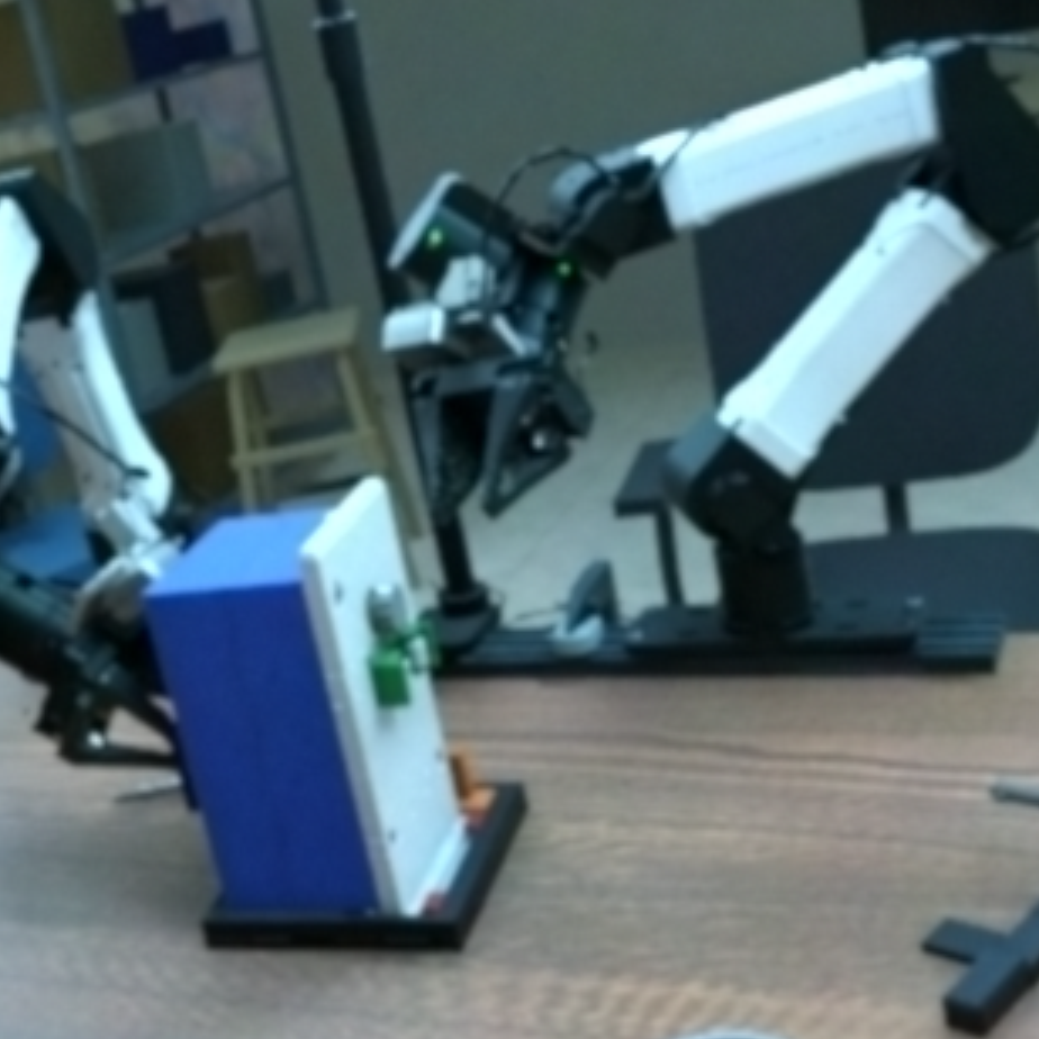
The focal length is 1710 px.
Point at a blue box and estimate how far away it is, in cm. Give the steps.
Pixel: (271, 720)
Endpoints: (235, 519), (279, 910)
Apparent size = sqrt((279 - 235)^2 + (910 - 519)^2) = 393 px
Physical size ≈ 22.8 cm
Depth = focal length * physical size / apparent size = 1710 * 22.8 / 393 = 99.2 cm
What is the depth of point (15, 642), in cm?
103.2
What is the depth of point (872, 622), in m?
1.15
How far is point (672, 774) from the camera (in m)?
1.08
